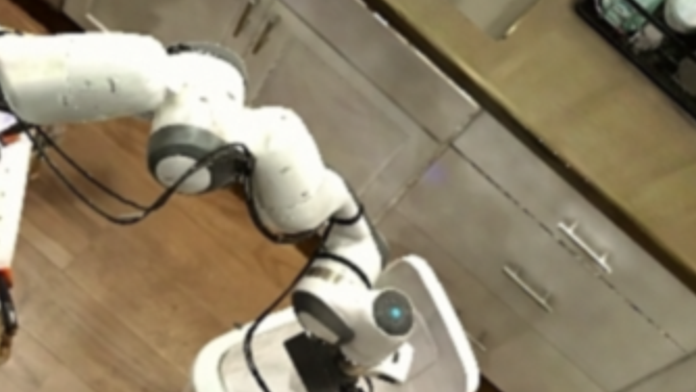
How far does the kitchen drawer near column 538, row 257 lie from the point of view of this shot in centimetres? It's 243 centimeters away.
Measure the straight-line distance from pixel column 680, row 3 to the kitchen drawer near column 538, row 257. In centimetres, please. Roughly 55 centimeters.
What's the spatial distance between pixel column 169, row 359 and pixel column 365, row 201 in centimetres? roughly 56 centimeters
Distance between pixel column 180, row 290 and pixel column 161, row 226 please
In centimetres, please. approx 16 centimeters
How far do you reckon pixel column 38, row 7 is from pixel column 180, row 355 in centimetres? I get 89 centimeters.
